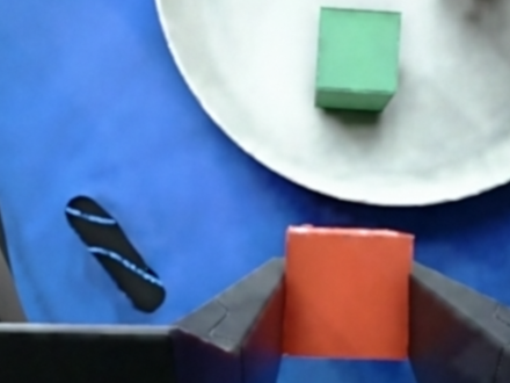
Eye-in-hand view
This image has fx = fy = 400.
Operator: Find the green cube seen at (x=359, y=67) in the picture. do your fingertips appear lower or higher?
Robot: Lower.
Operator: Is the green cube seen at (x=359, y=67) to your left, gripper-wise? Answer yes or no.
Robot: No.
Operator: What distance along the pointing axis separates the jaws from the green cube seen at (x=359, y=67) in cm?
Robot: 7.0 cm.
